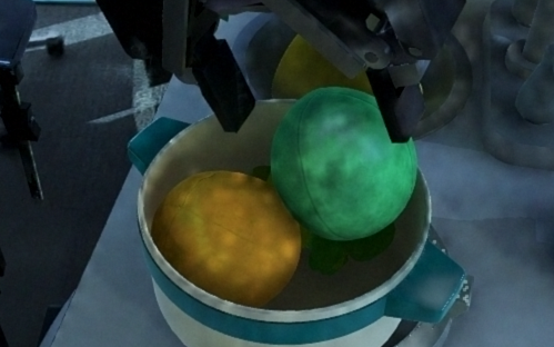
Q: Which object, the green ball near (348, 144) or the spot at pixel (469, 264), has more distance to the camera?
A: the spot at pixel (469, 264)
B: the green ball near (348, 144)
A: A
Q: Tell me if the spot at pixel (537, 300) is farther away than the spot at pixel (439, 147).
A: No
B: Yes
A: A
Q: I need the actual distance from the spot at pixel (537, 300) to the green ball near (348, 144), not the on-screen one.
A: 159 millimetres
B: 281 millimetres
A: A
